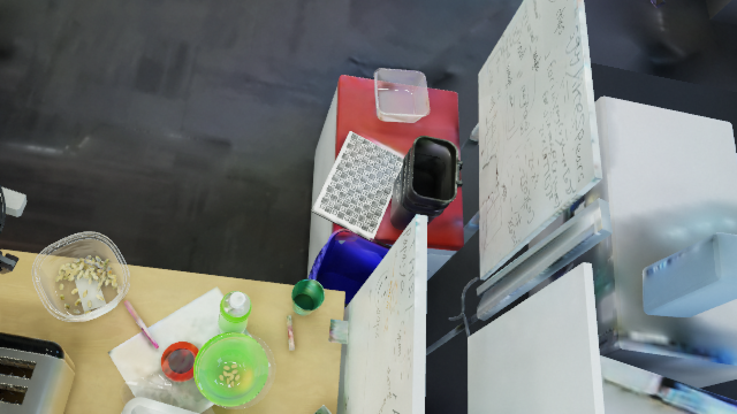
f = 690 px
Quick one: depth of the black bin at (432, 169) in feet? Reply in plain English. 6.6 ft.
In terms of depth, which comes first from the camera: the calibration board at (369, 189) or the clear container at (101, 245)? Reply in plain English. The clear container is nearer the lens.
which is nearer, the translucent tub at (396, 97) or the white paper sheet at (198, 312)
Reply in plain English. the white paper sheet
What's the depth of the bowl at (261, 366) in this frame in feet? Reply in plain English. Approximately 4.9 ft.
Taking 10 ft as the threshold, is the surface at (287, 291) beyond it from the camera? no
